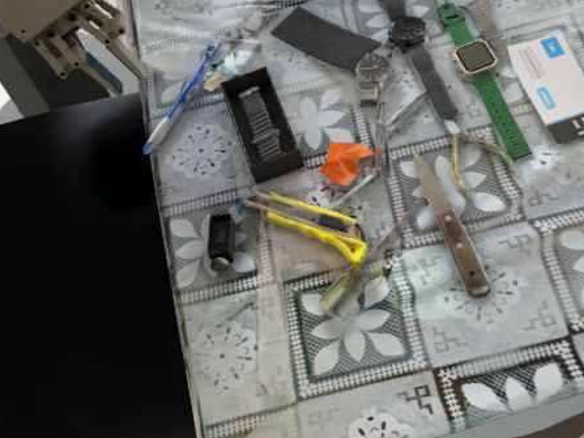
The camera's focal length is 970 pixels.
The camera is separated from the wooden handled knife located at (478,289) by 0.97 m.
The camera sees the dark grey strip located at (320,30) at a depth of 1.25 m.
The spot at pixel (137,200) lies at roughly 1.49 m from the camera.
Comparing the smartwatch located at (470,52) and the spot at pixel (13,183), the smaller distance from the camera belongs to the smartwatch located at (470,52).
